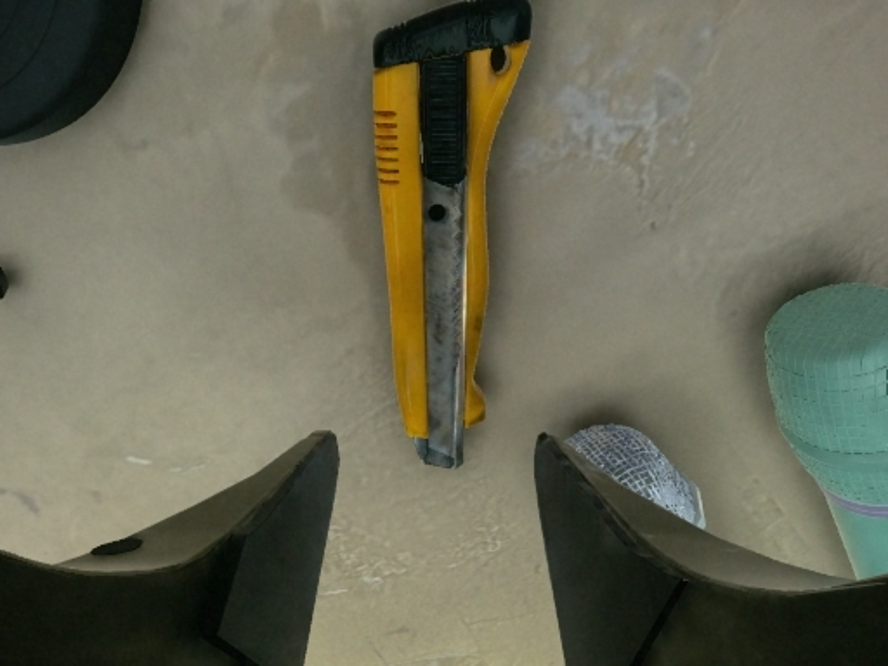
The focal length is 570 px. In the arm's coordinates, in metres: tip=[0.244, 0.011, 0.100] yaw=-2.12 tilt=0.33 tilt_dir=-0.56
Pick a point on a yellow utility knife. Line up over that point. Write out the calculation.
Yellow utility knife: at (451, 124)
Going straight down, the gripper lands at: (439, 347)
Error right in the picture ≈ 0.003 m
Error up in the picture ≈ 0.068 m
Picture right, in the arm's axes = (cos(yaw), sin(yaw)) = (cos(-2.12), sin(-2.12)) = (-0.522, -0.853)
Picture up, in the arm's axes = (-sin(yaw), cos(yaw)) = (0.853, -0.522)
Move = error right · picture right + error up · picture up = 0.003 · (-0.522, -0.853) + 0.068 · (0.853, -0.522) = (0.056, -0.038) m
Goal = tip + move = (0.244, 0.011) + (0.056, -0.038) = (0.300, -0.027) m
Length of the move = √(0.056² + (-0.038)²) = 0.068 m
Lined up before moving (within 0.02 m)? 0.068 ≥ 0.02, so no
